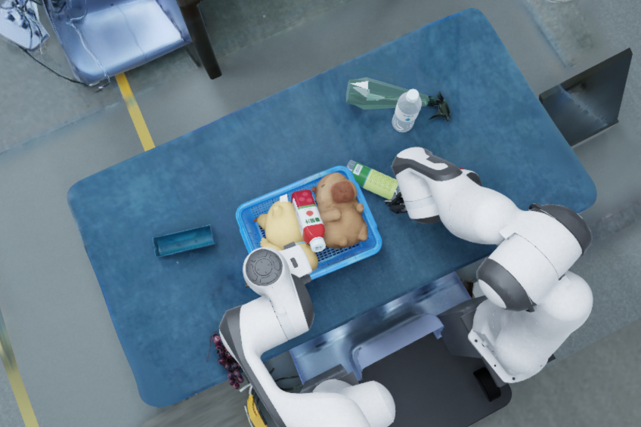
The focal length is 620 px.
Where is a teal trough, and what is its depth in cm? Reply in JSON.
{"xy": [203, 233], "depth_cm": 181.5}
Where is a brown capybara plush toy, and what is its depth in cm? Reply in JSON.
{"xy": [342, 221], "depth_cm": 167.2}
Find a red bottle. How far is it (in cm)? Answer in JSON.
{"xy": [314, 226], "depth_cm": 166.6}
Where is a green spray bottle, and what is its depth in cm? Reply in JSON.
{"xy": [367, 94], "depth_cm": 181.0}
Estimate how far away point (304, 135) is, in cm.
188.0
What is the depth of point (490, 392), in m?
2.238
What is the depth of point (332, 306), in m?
1.749
